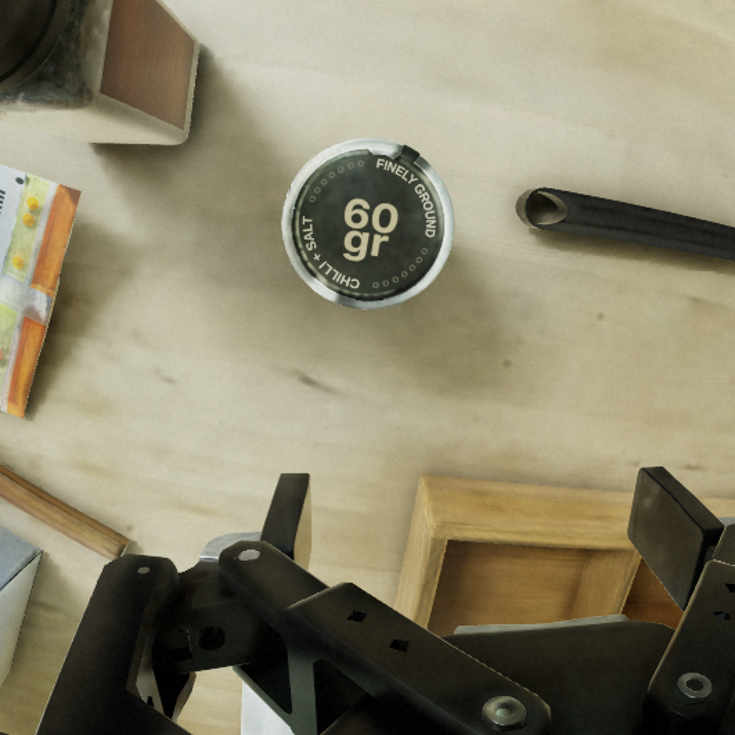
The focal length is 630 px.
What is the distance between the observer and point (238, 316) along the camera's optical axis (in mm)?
279

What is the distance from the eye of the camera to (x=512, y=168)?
0.266 metres

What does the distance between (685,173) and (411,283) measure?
173 millimetres

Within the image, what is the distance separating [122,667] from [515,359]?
240 mm

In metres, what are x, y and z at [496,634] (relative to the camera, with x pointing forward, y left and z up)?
(0.090, -0.020, -0.041)

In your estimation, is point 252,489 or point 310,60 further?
point 252,489

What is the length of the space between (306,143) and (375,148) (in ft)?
0.296

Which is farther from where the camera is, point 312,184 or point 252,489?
point 252,489

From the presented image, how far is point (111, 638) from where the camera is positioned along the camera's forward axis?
8.3 cm

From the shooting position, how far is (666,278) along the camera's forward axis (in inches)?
11.04

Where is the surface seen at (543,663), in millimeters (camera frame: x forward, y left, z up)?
(83, -26, -43)

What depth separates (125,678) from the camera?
74mm

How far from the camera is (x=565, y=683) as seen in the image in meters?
0.078

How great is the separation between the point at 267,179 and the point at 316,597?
213 millimetres

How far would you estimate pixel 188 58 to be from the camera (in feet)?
0.766

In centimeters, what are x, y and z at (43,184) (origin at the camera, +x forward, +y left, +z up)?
(21.8, 12.7, 7.2)

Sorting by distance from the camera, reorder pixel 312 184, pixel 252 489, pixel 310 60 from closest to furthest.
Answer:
pixel 312 184
pixel 310 60
pixel 252 489

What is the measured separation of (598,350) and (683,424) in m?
0.066

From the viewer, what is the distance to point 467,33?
251mm

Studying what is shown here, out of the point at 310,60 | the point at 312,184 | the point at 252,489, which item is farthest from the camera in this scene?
the point at 252,489

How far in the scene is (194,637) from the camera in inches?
4.04

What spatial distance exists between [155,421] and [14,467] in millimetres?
89
